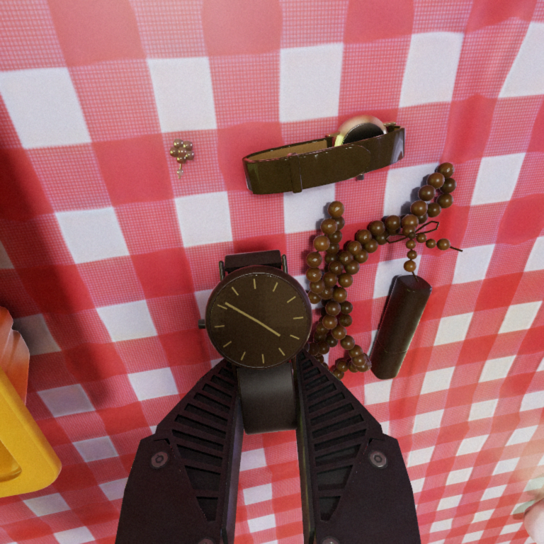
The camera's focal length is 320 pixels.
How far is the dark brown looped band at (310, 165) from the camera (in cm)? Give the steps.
Actual size ≈ 7.1 cm
Edge pixels: (248, 188), (405, 130)
Size in pixels = √((405 − 248)² + (188 − 130)²) = 167 px
Distance = focal length × actual size / size in pixels = 320 × 7.1 / 167 = 13.6 cm
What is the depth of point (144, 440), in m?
0.101
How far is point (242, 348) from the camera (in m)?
0.111
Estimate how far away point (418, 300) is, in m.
0.183
